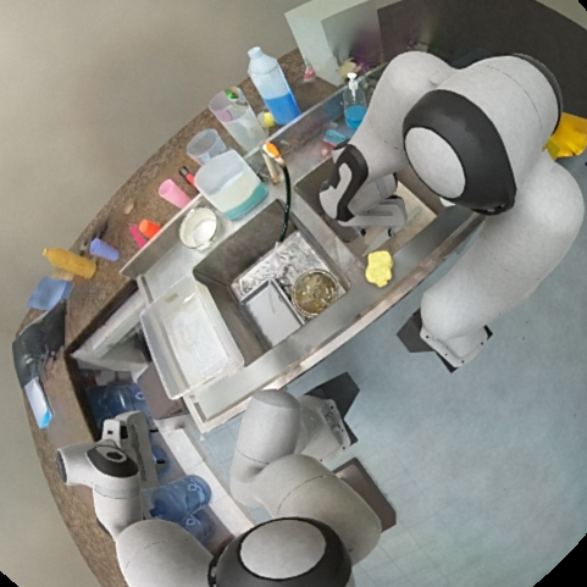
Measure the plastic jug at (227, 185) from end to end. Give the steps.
Physical span: about 17.9 cm
Endpoints: (209, 201), (249, 167)
Span in the image = sqrt((249 - 209)^2 + (201 - 167)^2) = 52 px
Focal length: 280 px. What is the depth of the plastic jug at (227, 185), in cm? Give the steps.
Distance = focal length * physical span / span in the image = 280 * 17.9 / 52 = 96.4 cm
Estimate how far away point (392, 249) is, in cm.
111.3
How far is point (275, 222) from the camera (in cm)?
114.9
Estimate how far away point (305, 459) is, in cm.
34.1
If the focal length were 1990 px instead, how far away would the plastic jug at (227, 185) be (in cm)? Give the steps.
Distance = focal length * physical span / span in the image = 1990 * 17.9 / 52 = 685.0 cm
